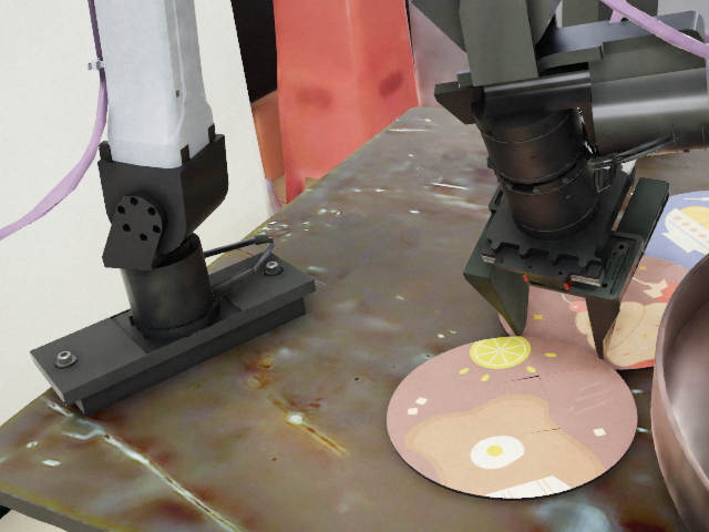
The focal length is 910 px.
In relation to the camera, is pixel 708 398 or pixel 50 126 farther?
pixel 50 126

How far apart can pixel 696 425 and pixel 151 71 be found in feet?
1.279

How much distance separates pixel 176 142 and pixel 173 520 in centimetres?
23.6

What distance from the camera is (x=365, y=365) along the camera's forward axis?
657mm

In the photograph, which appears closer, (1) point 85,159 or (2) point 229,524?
(2) point 229,524

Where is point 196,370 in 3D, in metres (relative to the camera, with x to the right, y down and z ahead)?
(-0.118, 0.078, 0.677)

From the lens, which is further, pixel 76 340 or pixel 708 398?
pixel 76 340

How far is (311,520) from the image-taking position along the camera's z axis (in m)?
0.527

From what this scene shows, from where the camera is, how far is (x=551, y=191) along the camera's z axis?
1.751 ft

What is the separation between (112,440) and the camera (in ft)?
2.019

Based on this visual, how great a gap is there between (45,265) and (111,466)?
1108 mm

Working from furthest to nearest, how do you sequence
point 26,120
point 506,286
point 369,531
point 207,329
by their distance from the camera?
point 26,120 > point 207,329 > point 506,286 > point 369,531

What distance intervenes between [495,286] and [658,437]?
156 millimetres

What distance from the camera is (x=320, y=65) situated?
2268mm

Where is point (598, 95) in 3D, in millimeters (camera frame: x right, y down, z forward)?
(130, -91, 484)

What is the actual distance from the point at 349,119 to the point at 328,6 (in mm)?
279

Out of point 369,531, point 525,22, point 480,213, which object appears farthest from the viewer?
point 480,213

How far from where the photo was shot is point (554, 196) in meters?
0.538

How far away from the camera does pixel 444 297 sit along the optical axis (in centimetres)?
72.5

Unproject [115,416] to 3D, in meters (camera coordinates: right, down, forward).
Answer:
(-0.168, 0.106, 0.639)

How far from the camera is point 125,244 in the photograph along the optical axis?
621 mm

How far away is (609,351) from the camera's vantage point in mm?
630

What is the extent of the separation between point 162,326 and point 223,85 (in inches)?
53.59
